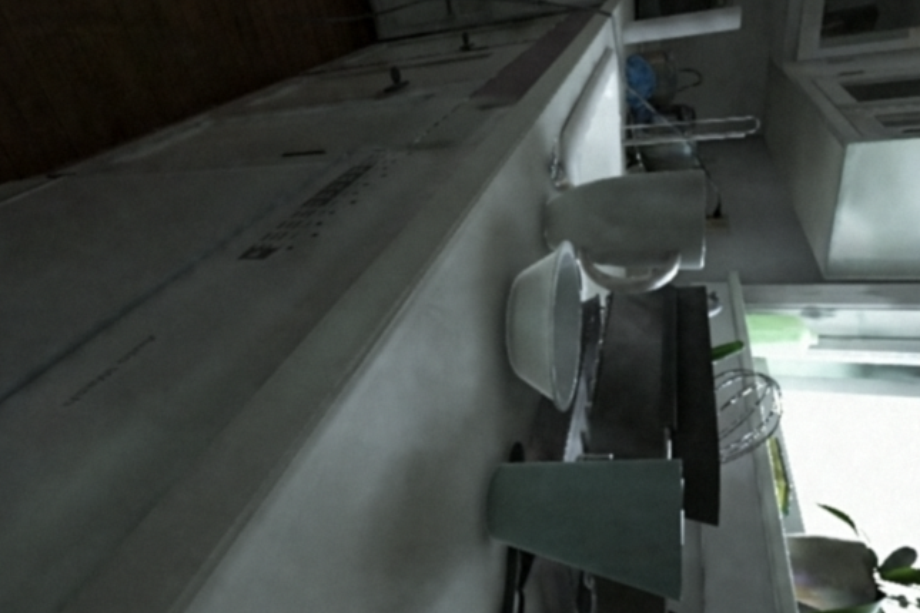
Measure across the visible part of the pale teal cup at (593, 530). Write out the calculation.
True size ≈ 13.0 cm
Edges: (486, 530), (681, 530)
Apparent size = 681 - 486 = 195 px
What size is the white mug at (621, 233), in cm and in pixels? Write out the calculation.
True size ≈ 14.9 cm
Edges: (546, 238), (704, 229)
Apparent size = sqrt((704 - 546)^2 + (238 - 229)^2) = 158 px
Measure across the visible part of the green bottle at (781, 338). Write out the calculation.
True size ≈ 9.4 cm
Edges: (781, 315), (781, 357)
Apparent size = 357 - 315 = 42 px
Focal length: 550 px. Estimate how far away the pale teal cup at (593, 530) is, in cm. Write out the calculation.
Depth = focal length * true size / apparent size = 550 * 13.0 / 195 = 36.7 cm
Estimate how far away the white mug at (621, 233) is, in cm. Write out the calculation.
Depth = focal length * true size / apparent size = 550 * 14.9 / 158 = 51.9 cm
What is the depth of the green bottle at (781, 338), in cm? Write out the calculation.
Depth = focal length * true size / apparent size = 550 * 9.4 / 42 = 123.1 cm
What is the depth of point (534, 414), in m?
0.53
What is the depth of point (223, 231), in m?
0.45
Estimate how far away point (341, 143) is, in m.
0.73
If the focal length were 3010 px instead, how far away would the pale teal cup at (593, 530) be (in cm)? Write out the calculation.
Depth = focal length * true size / apparent size = 3010 * 13.0 / 195 = 200.7 cm
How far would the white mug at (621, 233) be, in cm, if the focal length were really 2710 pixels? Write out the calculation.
Depth = focal length * true size / apparent size = 2710 * 14.9 / 158 = 255.6 cm
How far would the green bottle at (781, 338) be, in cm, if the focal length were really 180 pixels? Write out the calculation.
Depth = focal length * true size / apparent size = 180 * 9.4 / 42 = 40.3 cm
